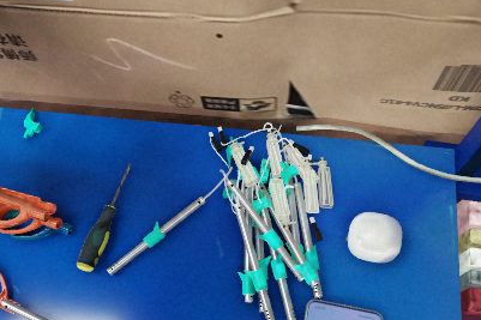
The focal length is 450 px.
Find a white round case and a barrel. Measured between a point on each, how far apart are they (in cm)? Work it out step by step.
White round case: at (379, 233), depth ≈ 45.9 cm
Barrel: at (277, 258), depth ≈ 47.3 cm
Gap across the image ≈ 10.7 cm
Depth gap = 47.3 - 45.9 = 1.4 cm
Distance = √(gap across the image² + depth gap²) = √(10.7² + 1.4²) = 10.8 cm
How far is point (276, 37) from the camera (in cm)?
42.4
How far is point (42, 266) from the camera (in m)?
0.502
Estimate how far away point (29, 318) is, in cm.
46.9
